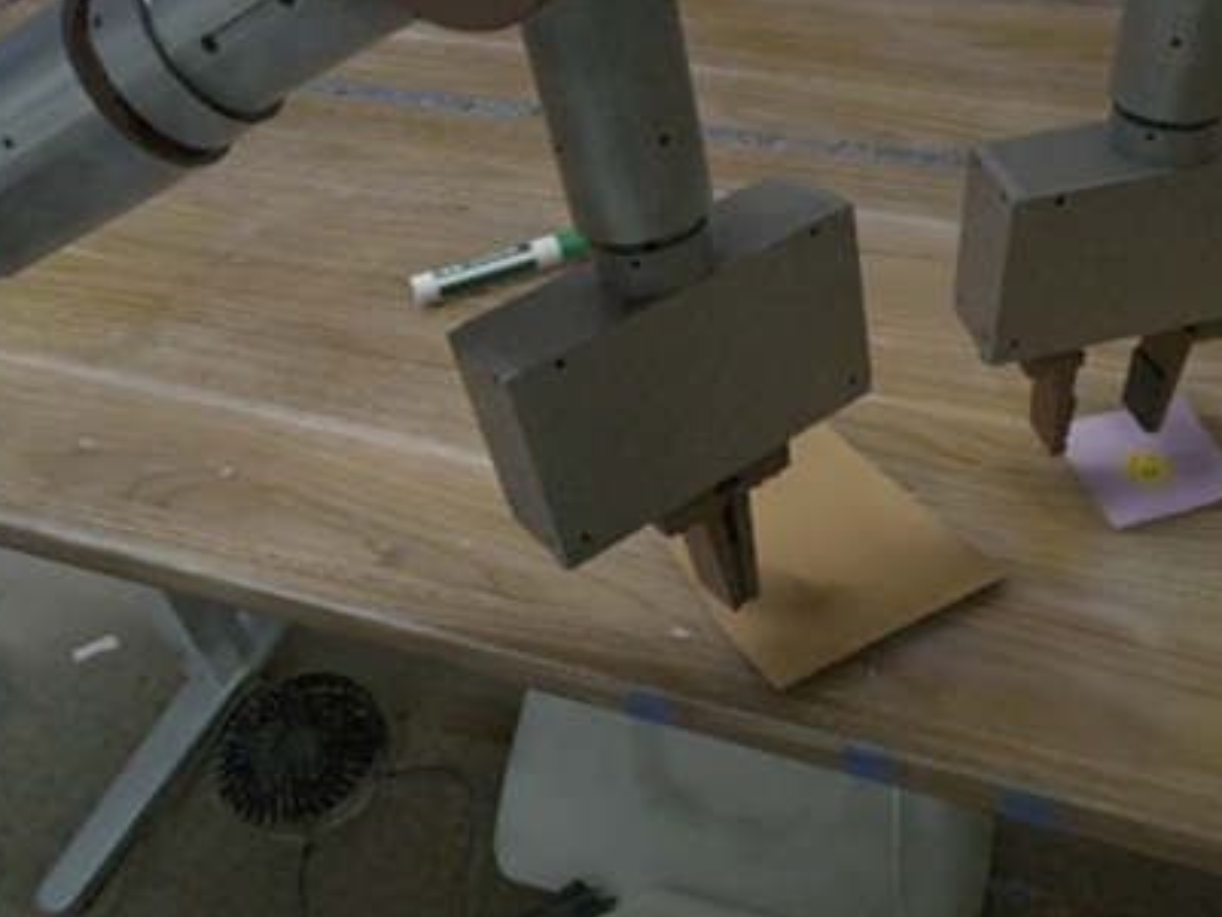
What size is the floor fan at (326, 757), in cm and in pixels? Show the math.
Actual size ~ 21.8 cm
Endpoints: (217, 757), (389, 757)
Size in pixels = 389 - 217 = 172 px
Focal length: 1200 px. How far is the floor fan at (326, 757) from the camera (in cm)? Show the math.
Distance from the camera = focal length * actual size / size in pixels = 1200 * 21.8 / 172 = 152.1 cm
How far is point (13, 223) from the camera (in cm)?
36.1
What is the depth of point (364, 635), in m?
0.585
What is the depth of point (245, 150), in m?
0.894
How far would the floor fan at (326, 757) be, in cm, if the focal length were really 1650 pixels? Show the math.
Distance from the camera = focal length * actual size / size in pixels = 1650 * 21.8 / 172 = 209.1 cm
